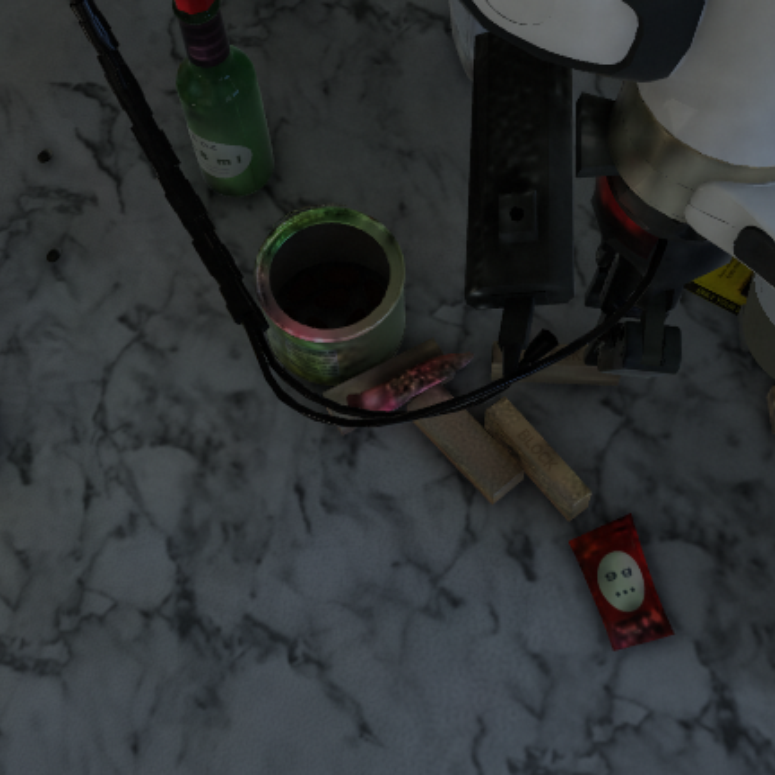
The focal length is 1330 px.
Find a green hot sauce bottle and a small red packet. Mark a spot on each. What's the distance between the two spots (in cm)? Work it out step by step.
Green hot sauce bottle: at (207, 85), depth ≈ 77.3 cm
Small red packet: at (609, 583), depth ≈ 73.0 cm
Difference in the image plane ≈ 36.2 cm
Depth difference = 77.3 − 73.0 = 4.3 cm
Total distance = √(difference in the image plane² + depth difference²) = √(36.2² + 4.3²) = 36.5 cm
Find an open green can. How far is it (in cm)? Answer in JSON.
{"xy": [366, 343], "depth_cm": 76.5}
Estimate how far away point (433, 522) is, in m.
0.760
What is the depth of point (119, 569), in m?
0.762
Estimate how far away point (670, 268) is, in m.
0.603
